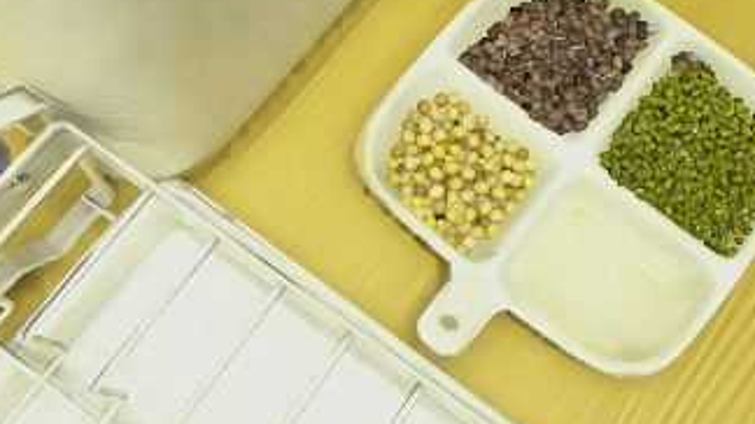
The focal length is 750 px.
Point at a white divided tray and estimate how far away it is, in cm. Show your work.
Location: (572, 222)
Opposite edges: (403, 75), (722, 302)
Size in pixels = sqrt((722 - 403)^2 + (302 - 75)^2) = 392 px
True size: about 16.5 cm
Distance from the camera = focal length * true size / size in pixels = 750 * 16.5 / 392 = 31.6 cm
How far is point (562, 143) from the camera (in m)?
0.332
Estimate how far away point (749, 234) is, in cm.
32.4
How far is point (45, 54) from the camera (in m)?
0.219
